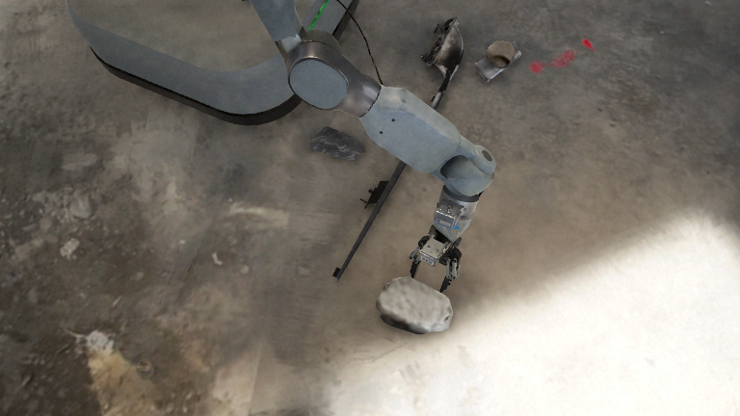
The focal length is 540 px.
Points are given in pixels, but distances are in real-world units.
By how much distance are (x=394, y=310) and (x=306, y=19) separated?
671mm

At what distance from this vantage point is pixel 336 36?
137.6 centimetres

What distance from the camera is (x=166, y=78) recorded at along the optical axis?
49.11 inches

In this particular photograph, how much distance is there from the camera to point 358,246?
1227mm

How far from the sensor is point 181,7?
3.854ft

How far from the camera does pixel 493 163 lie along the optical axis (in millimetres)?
1018

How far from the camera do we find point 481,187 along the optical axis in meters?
1.015

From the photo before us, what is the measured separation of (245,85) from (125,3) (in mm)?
327

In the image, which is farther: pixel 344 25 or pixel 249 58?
pixel 344 25

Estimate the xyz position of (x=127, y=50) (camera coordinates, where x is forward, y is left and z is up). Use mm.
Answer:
(1204, 544, 354)

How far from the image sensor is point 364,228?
1.235 m

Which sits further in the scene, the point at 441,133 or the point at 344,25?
the point at 344,25

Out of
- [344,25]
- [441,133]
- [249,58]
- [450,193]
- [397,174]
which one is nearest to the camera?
[441,133]

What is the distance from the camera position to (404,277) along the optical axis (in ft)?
3.862

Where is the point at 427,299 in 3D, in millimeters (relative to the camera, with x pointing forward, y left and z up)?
(1145, -122, -195)

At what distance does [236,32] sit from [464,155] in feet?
1.849

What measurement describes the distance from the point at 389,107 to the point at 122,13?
0.684 metres

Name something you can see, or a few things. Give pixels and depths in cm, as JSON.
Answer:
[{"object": "tapered grey metal slab", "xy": [487, 73], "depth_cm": 139.4}, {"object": "large off-white chunk", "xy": [436, 310], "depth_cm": 114.3}, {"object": "crumpled dark grey sheet", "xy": [345, 142], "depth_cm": 134.7}]
